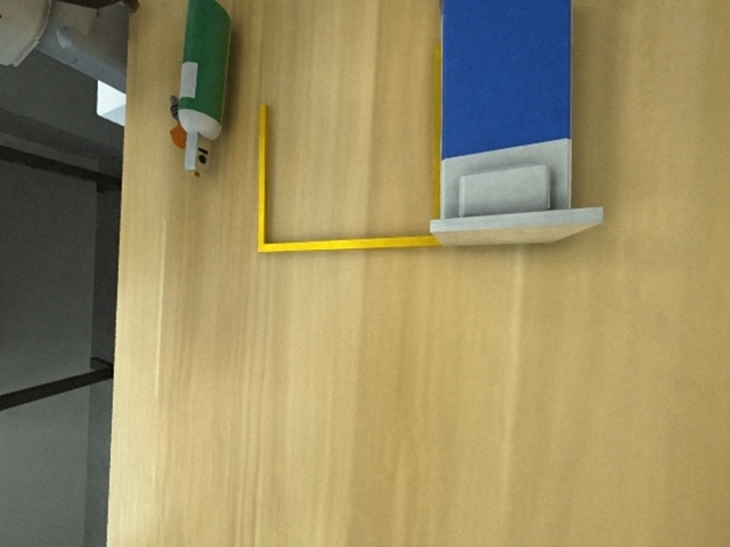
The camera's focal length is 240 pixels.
i need the depth for pixel (x=219, y=266)
(Unit: centimetres)

21.6

whether the cylinder at (x=197, y=87) is farther from the viewer than the bed at (x=509, y=117)
(Y/N)

Y

the camera and pixel (x=404, y=222) less than 23 centimetres apart? (Y/N)

Y

Pixel (x=371, y=56) or pixel (x=699, y=178), which one's closer?

pixel (x=699, y=178)

Estimate how far from the lens pixel (x=682, y=377) is. (Unit: centimetres)

10.3

Tell me the distance from the viewpoint to pixel (x=649, y=124). (Unit: centimetres)

10.8

Estimate how far pixel (x=404, y=222) lies from the bed at (x=509, y=117) in the physical scene. (Unit: centimetres)

7.0

